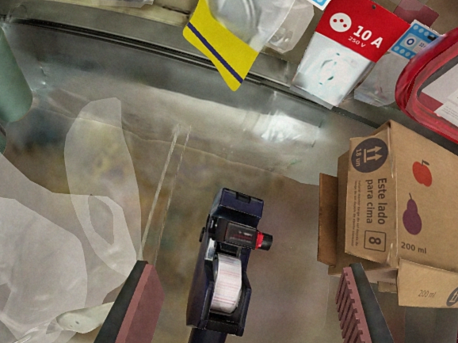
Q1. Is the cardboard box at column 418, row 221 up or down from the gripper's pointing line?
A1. Move the gripper down.

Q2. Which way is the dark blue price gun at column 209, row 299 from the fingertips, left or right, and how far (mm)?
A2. From here, 37 mm left.

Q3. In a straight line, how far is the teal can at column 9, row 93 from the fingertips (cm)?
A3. About 33.6 cm.

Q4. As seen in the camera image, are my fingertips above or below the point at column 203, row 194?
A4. In the camera image, the fingertips are below the point at column 203, row 194.

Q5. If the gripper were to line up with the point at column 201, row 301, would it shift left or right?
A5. Should be left.

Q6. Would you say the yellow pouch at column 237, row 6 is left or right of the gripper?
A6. Confirmed: left.

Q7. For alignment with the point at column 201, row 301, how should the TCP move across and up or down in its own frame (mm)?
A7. It's 45 mm left and 104 mm down.

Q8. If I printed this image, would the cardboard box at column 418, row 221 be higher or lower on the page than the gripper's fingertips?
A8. In the image, the cardboard box at column 418, row 221 appears higher than the gripper's fingertips.

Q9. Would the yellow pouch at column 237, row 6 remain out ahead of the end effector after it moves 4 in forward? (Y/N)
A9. Y.

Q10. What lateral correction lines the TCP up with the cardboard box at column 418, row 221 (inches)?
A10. For the cardboard box at column 418, row 221: 6.7 in right.

